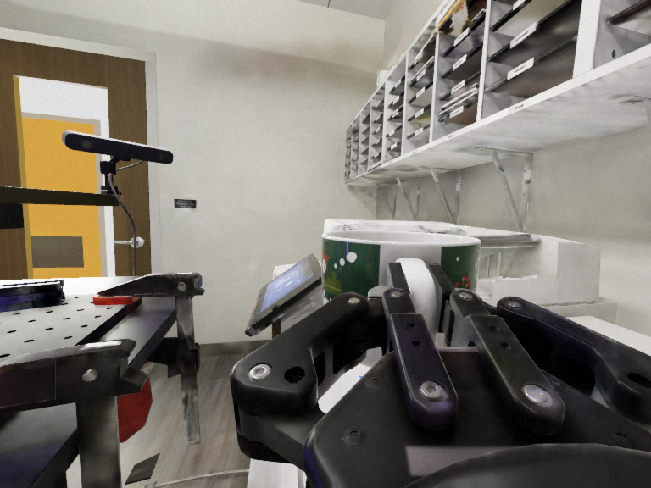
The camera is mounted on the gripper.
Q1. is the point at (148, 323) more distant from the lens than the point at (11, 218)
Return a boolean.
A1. False

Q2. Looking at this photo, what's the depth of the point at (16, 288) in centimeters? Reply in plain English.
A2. From where the picture was taken, the point at (16, 288) is about 35.8cm away.

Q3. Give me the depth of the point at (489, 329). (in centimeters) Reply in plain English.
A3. By my estimate, the point at (489, 329) is 8.8cm from the camera.

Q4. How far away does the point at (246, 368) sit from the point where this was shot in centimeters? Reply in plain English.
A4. From where the picture was taken, the point at (246, 368) is about 8.5cm away.

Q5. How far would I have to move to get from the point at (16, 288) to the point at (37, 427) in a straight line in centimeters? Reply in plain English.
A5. Between the point at (16, 288) and the point at (37, 427), the distance is 22.5cm.

